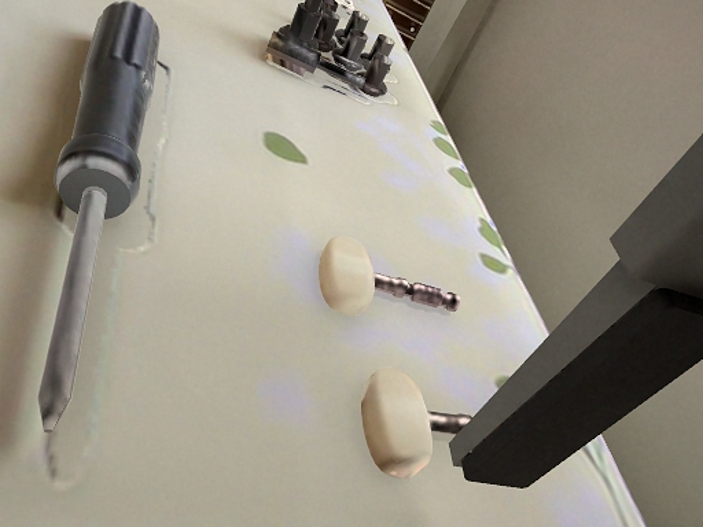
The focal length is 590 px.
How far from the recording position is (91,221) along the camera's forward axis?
0.115 m

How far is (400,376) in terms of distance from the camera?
12.7cm

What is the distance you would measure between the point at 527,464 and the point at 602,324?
3.0 cm

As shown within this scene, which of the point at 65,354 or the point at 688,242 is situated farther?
the point at 65,354

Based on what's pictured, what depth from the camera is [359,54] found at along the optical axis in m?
0.240

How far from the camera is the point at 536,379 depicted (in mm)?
83

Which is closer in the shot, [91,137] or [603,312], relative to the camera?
[603,312]

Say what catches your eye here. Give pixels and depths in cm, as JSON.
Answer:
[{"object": "black handled screwdriver", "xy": [88, 184], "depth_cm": 12.1}, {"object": "black bushing", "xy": [359, 39], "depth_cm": 23.4}, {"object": "cream tuner key", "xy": [387, 434], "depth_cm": 11.5}]

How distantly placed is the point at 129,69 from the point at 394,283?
8.6 centimetres

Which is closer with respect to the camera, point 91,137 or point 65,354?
point 65,354

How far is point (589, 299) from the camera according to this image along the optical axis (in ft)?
0.253

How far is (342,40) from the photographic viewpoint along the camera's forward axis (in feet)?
0.834

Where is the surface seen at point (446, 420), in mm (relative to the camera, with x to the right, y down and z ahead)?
(20, 34, 126)

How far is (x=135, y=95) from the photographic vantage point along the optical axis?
0.143m

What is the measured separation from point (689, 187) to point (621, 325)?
0.061 feet

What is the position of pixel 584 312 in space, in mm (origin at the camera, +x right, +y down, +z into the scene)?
(31, 6, 77)

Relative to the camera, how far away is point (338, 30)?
0.258 metres
